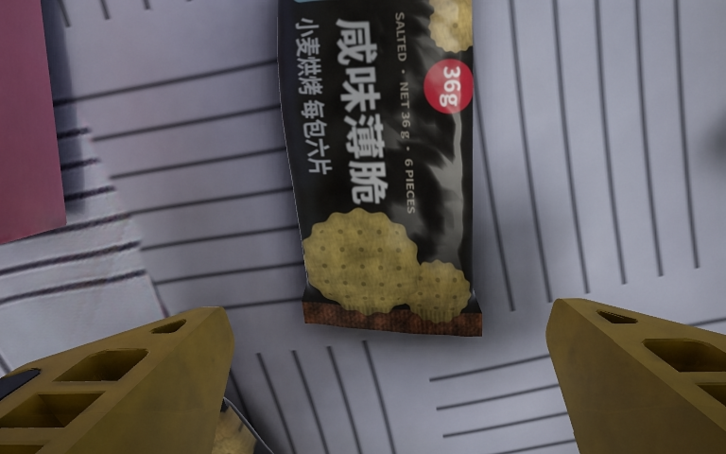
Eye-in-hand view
Prompt: The black cracker pack at <402, 224> is how far from the camera (cm)?
Response: Roughly 11.9 cm.

Prompt: I'm wondering how far the surface at <120, 209> is from the black cracker pack at <402, 224>. Give it in cm.
Response: Somewhere around 9.7 cm.

Prompt: Give the depth of the surface at <161, 174> relative to the camera. Give it in cm.
Response: 13.6 cm or so.

